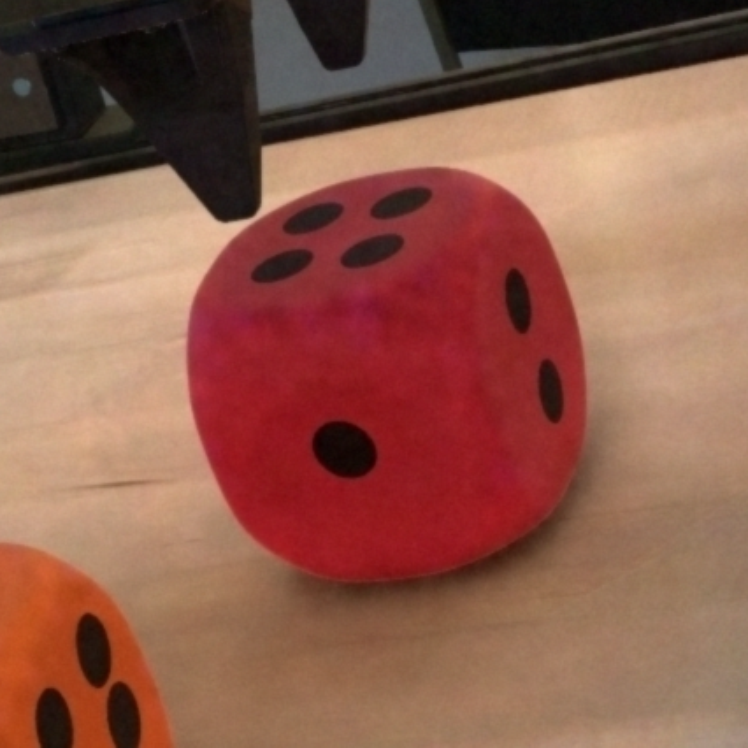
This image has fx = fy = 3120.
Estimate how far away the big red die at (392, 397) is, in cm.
83.0
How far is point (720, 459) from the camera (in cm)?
79.6
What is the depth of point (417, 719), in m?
0.736
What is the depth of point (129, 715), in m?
0.701
